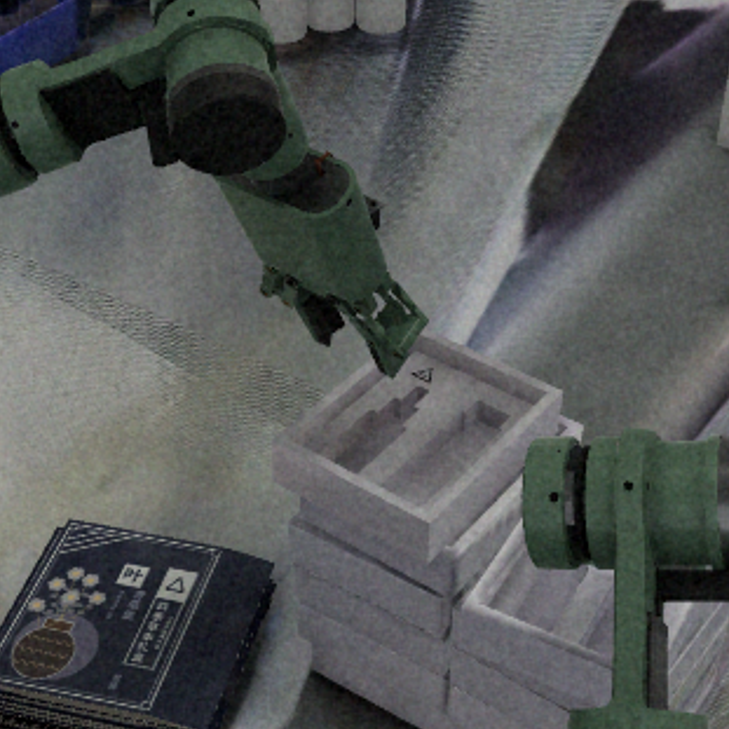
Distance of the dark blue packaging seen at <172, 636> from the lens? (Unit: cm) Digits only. 112
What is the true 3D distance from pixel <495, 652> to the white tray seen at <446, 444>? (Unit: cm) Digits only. 17
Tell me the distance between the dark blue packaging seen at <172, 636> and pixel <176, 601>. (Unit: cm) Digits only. 4
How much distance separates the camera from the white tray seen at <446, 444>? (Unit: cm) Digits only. 107
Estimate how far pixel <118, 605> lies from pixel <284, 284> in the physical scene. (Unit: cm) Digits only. 33
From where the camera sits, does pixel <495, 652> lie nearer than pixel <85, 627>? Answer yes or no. yes
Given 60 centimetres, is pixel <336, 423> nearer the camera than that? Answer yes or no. no
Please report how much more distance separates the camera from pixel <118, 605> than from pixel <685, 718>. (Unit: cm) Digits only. 59
